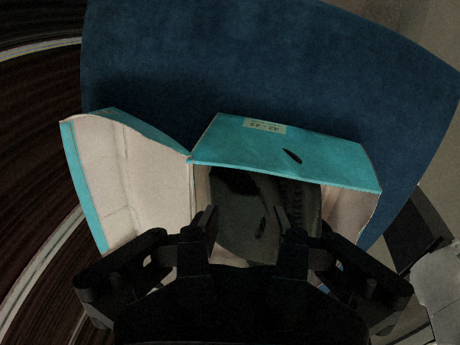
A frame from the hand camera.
Input: For this image, determine the depth of the spot at pixel (429, 72).
Output: ~19.8 centimetres
Input: How much should the claw move across and up or down to aim at the spot at pixel (267, 61)?
Output: 2.5 centimetres right, then 14.3 centimetres up
Input: how far till the fingertips are even with the spot at pixel (267, 61)
Output: ~11.5 centimetres
Input: Is the spot at pixel (429, 72) left or right of the robot hand?
Output: Right
Input: Tell me whether the jaws would still fall short of the spot at pixel (249, 119) once pushed 18 centimetres along their axis.
Output: No
Input: L/R offset to the spot at pixel (249, 119) from the tips?
Output: 0.4 centimetres right
